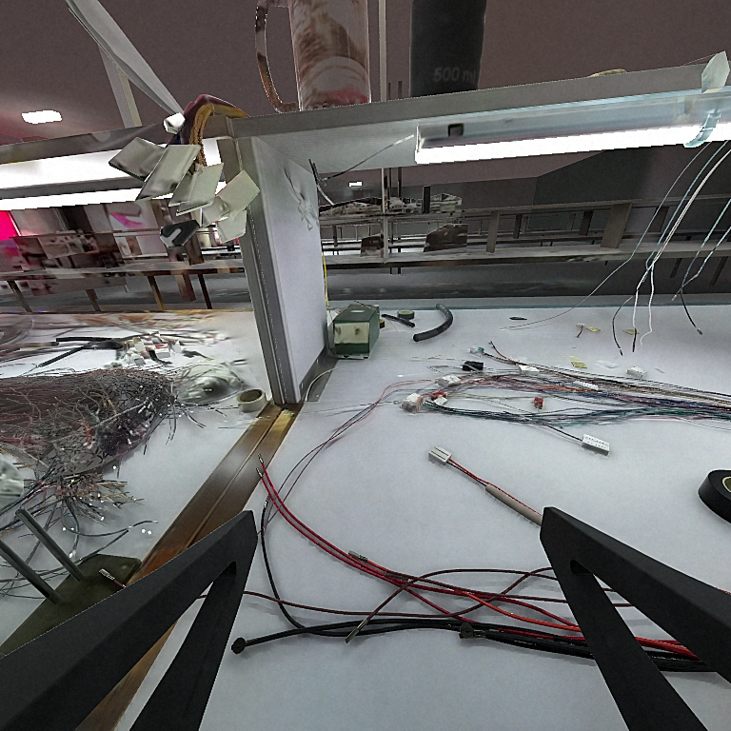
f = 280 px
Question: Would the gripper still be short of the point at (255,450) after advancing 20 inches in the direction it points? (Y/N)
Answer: N

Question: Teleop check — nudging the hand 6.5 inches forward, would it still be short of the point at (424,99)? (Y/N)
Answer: Y

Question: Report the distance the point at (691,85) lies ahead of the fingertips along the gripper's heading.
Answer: 9.1 inches

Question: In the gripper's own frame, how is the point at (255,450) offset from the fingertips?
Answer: 6.2 inches to the left, 4.9 inches down, 8.9 inches forward

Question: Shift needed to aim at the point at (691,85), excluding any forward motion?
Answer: 10.5 inches to the right, 9.7 inches up

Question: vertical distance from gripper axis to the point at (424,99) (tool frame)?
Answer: 9.9 inches up

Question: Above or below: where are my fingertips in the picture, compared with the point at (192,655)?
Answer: above

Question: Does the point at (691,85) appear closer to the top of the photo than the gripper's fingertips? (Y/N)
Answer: Y

